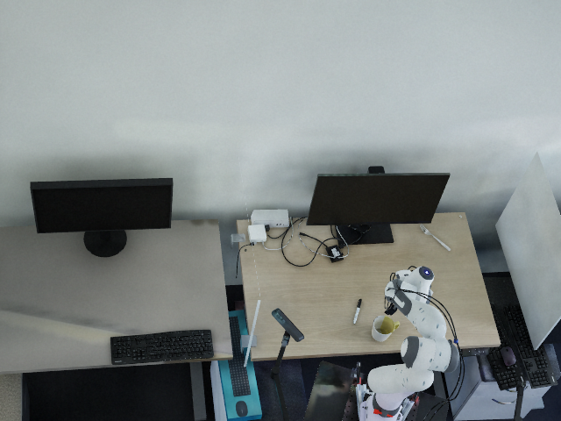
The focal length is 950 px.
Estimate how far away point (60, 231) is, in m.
4.28
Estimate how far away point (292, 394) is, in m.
4.36
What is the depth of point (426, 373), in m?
3.50
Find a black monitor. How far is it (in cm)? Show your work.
Position in the image: (369, 201)
Edge pixels: (310, 205), (437, 205)
Span in the image = 437 - 310 = 127 px
Real span ≈ 61.6 cm
Distance = focal length × real span / span in the image = 950 × 61.6 / 127 = 460.8 cm
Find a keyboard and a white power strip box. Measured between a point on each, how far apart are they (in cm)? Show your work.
Keyboard: at (182, 343), depth ≈ 418.3 cm
White power strip box: at (267, 216), depth ≈ 459.5 cm
Offset across the image ≈ 67.0 cm
Depth offset = 459.5 - 418.3 = 41.2 cm
Total distance = √(offset across the image² + depth offset²) = √(67.0² + 41.2²) = 78.7 cm
